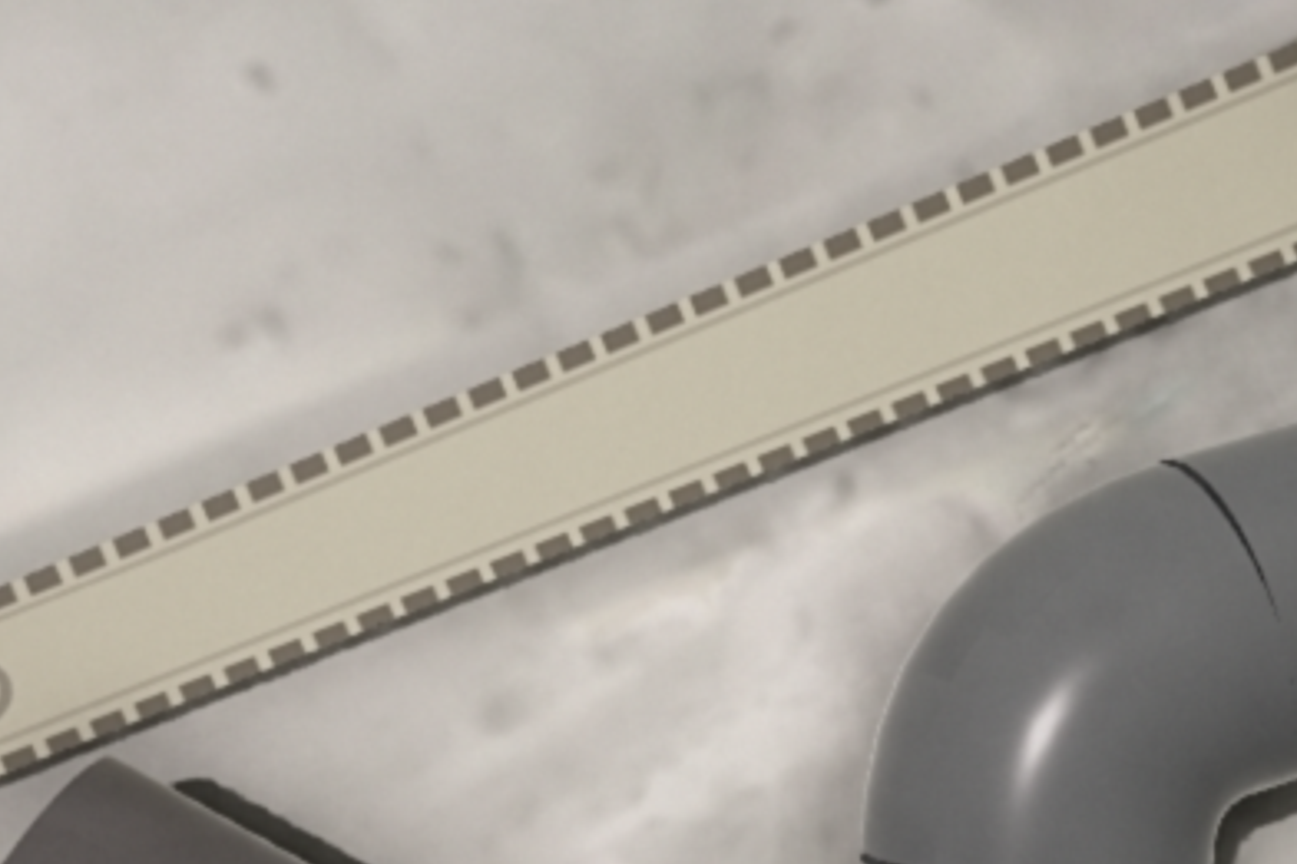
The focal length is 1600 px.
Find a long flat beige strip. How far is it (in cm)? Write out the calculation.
Location: (1024, 253)
Edges: (675, 303), (745, 479)
Size in the image = sqrt((745 - 675)**2 + (479 - 303)**2) = 189 px
Physical size ~ 1.8 cm
Distance = focal length * physical size / size in the image = 1600 * 1.8 / 189 = 15.2 cm
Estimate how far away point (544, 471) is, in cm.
15.1
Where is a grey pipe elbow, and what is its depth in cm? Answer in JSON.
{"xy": [1172, 703], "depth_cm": 12.4}
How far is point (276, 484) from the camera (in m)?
0.150
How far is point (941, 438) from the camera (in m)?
0.154
